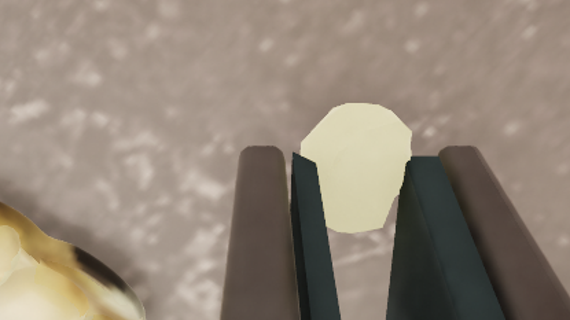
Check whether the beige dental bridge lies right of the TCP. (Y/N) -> N
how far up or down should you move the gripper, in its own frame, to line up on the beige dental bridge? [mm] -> Offset is 23 mm down.
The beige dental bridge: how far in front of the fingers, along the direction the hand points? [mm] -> Roughly 20 mm.
